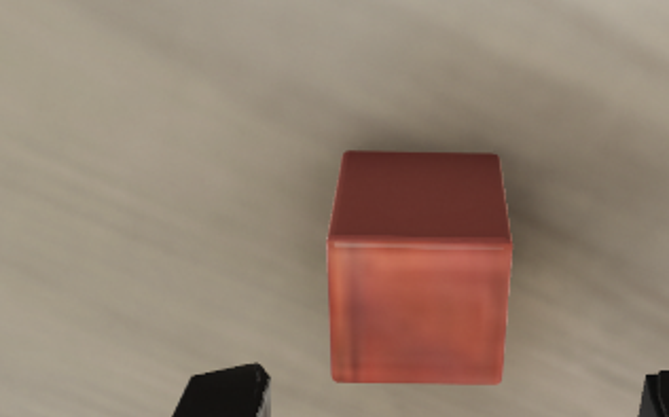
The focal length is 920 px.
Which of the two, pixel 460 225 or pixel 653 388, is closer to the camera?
pixel 653 388

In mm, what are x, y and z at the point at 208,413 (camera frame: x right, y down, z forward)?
(-15, 25, 119)

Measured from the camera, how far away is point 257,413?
0.12m

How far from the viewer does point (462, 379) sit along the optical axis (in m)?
0.15

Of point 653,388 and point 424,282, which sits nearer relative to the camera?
point 653,388

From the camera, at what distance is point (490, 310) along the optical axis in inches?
5.79

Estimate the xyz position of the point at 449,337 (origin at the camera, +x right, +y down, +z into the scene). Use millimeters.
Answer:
(19, 21, 151)

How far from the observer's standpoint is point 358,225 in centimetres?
14.6

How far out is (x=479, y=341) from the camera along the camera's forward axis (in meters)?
0.15

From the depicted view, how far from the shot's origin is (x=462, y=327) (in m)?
0.15

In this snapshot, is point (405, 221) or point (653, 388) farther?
point (405, 221)

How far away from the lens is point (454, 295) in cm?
14.6

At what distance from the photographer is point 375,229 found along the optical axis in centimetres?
14.5

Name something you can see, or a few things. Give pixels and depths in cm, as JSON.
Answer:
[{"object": "red cube", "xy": [396, 274], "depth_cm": 14.5}]

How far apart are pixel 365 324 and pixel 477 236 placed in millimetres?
24
